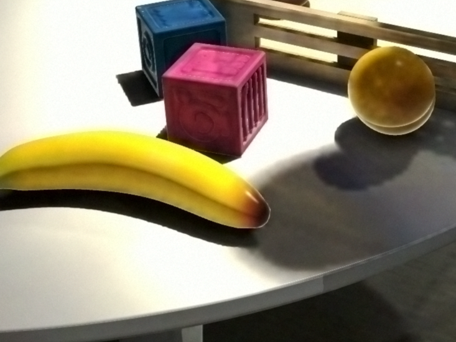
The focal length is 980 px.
Compute the depth of the yellow round fruit @ (377,96) in camera coordinates. Report lengths in cm. Number only. Answer: 63.0
is the yellow round fruit @ (377,96) over 8 centimetres wide
Answer yes or no. Answer: No.
How far is the pink block @ (216,111) from where the picture was taken? Report lengths in cm. Number only. Answer: 63.2
